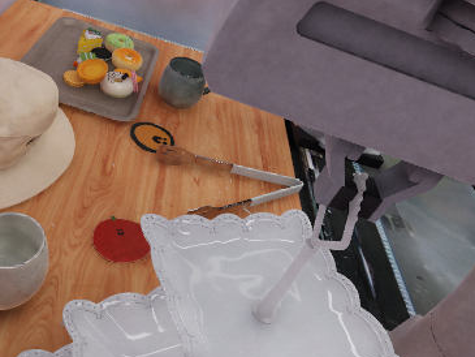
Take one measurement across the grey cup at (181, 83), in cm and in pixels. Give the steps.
Physical size ≈ 9.9 cm
Edges: (166, 65), (197, 101)
Apparent size = √((197 − 166)² + (101 − 65)²) = 48 px
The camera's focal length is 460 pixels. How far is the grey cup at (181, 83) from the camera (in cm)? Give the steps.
Depth = focal length × physical size ÷ apparent size = 460 × 9.9 ÷ 48 = 94.9 cm
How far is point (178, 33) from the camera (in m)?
1.29
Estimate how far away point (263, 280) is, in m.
0.32
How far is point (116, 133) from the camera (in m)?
0.85
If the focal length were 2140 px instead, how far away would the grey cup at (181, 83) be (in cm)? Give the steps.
Depth = focal length × physical size ÷ apparent size = 2140 × 9.9 ÷ 48 = 441.4 cm
